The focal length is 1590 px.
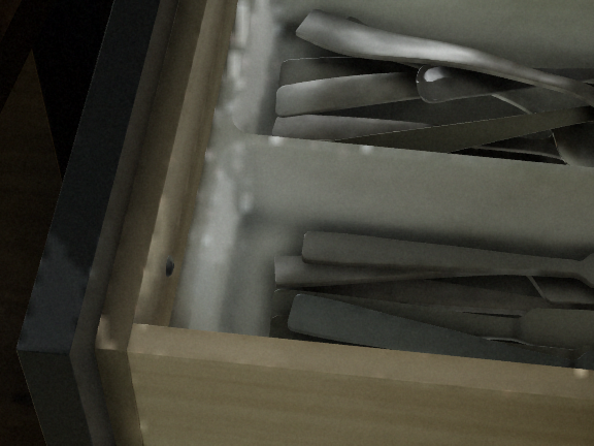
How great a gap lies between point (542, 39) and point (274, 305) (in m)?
0.20

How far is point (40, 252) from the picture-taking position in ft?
5.36

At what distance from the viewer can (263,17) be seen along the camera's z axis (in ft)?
2.51

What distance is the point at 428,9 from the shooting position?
777 mm

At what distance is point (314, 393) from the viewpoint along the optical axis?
596mm

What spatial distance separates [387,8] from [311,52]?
0.04 metres

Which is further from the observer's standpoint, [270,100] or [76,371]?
[270,100]

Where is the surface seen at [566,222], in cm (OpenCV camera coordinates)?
(12.0, 0.0, 70.7)

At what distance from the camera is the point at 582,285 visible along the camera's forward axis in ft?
2.30

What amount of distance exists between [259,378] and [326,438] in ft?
0.16

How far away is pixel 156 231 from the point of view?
627 mm

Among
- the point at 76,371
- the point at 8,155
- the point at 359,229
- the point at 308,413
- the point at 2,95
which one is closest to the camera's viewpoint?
the point at 76,371

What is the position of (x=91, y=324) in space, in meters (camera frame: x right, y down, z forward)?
(-0.075, 0.037, 0.584)

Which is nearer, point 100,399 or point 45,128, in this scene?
point 100,399

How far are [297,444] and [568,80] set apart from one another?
0.21 metres

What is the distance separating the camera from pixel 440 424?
1.976ft

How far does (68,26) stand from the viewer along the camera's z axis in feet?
3.34
